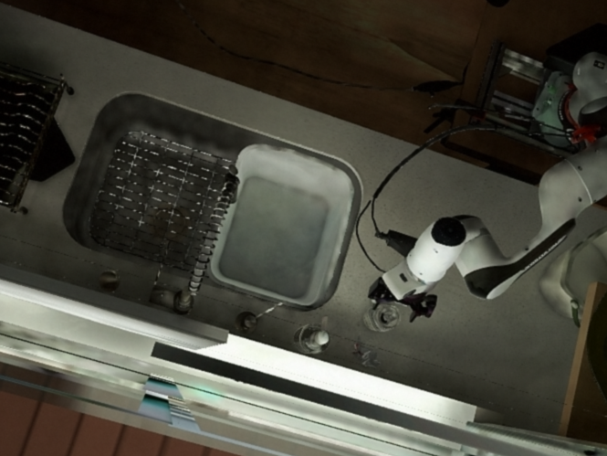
### Looking at this photo, what's the depth of point x=287, y=264? [m] Round it. Tell me briefly.
The camera is 2.3 metres from point x=287, y=264.

### Report the depth value at point x=216, y=34. [m] Round it. Tell me briefly.
3.1 metres, roughly.

### Quick one: depth of point x=132, y=17? [m] Round it. Tell me briefly.
Maybe 3.0 metres.

### Could you figure out which of point x=459, y=247 and point x=315, y=162 is farther away? Tell me briefly.
The farther one is point x=315, y=162.

### Please report the distance between the lens and point x=501, y=166. [m] Round it. Tell me briefly.
Approximately 2.5 metres.

### Distance, point x=501, y=166 to point x=459, y=247? [m] Round it. Tell me briefly.
They're about 0.9 metres apart.

